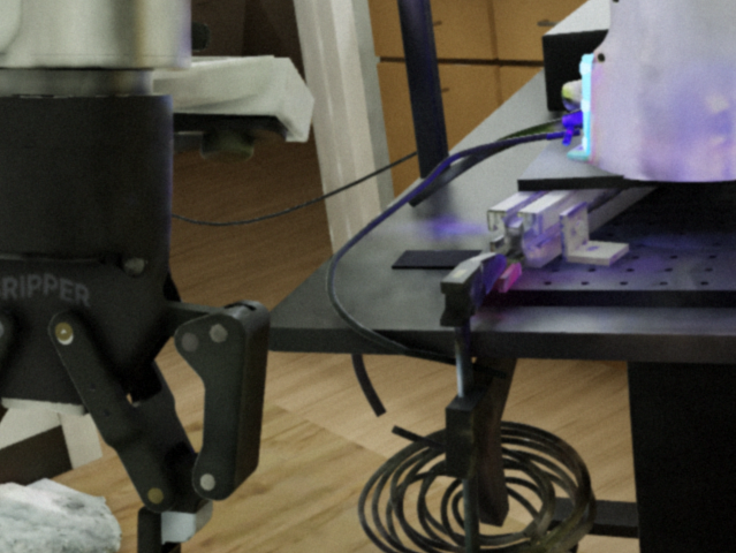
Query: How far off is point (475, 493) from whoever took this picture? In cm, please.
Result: 78.9cm
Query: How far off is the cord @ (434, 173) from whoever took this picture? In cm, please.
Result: 92.0cm
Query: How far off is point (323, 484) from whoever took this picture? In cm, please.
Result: 212.6cm
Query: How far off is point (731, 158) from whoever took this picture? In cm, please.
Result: 78.5cm
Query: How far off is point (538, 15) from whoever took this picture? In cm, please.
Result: 218.6cm
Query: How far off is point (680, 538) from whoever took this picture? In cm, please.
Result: 85.0cm
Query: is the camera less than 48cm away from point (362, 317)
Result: no
